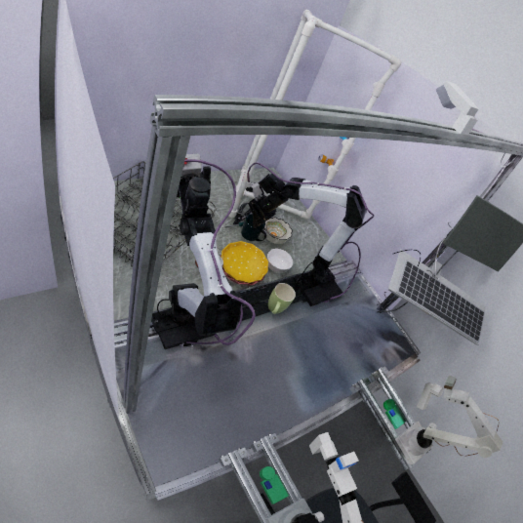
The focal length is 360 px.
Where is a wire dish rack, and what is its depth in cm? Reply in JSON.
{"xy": [127, 256], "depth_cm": 132.1}
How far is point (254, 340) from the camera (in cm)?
123.6
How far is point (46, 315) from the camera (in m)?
1.833
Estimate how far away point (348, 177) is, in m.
1.624
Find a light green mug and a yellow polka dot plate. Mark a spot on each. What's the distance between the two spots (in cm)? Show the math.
Light green mug: pixel (284, 295), depth ≈ 134.6 cm
Yellow polka dot plate: pixel (235, 257), depth ≈ 144.2 cm
Offset in the image plane ≈ 23.0 cm
Depth offset = 144.2 - 134.6 = 9.6 cm
Total distance = sqrt(offset in the image plane^2 + depth offset^2) = sqrt(23.0^2 + 9.6^2) = 24.9 cm
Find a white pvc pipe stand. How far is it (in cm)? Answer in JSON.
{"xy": [307, 26], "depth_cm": 99.7}
